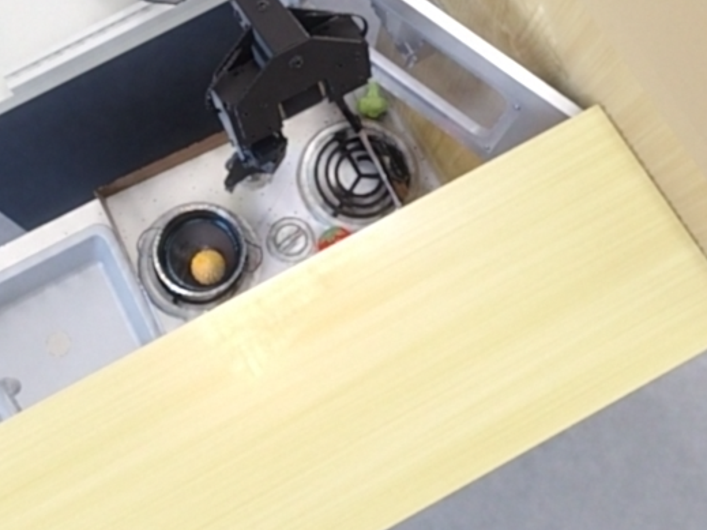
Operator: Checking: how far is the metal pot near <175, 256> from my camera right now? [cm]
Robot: 96.9 centimetres
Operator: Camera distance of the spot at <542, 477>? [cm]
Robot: 158.5 centimetres
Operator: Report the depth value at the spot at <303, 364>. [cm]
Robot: 56.7 centimetres
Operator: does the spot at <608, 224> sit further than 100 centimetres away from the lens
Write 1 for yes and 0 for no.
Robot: 0
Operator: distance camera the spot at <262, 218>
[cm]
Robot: 100.4 centimetres
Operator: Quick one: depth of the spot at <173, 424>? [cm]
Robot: 55.4 centimetres
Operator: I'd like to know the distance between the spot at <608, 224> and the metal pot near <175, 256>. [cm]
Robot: 51.3 centimetres
